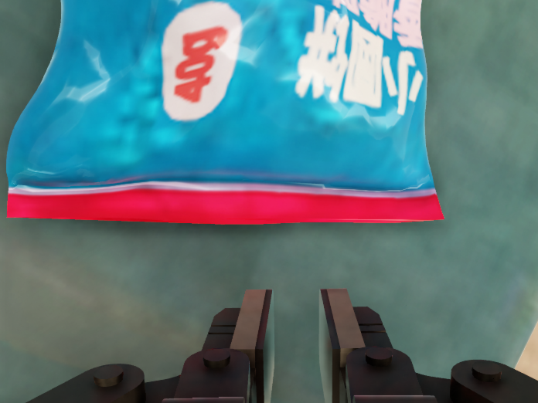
### need to line up on pixel <534, 147>, how much each way
9.0 cm to the right and 3.5 cm up

### how much left or right till im lined up with pixel <219, 7>
1.7 cm to the left

### Say the depth of pixel <219, 7>.
approx. 13.9 cm

### Distance from the jaw tips to pixel <534, 147> along the approach axis?
approx. 8.8 cm

### Am I supposed to move up or down in my camera frame to point at pixel <219, 7>?
up

### how much distance between gripper fingers and pixel <534, 304>
approx. 12.8 cm

